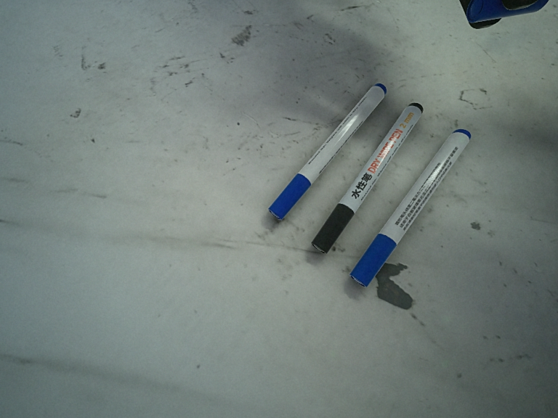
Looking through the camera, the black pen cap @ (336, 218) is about 15.2 cm away.
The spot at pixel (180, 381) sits 14.4 cm from the camera.
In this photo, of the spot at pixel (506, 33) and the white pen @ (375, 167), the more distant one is the spot at pixel (506, 33).
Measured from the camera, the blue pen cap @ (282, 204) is 15.8 cm away.
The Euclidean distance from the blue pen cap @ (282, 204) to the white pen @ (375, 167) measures 7.1 cm.
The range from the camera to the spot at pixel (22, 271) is 17.2 cm.
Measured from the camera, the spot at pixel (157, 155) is 19.2 cm away.
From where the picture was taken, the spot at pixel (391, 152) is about 16.4 cm away.
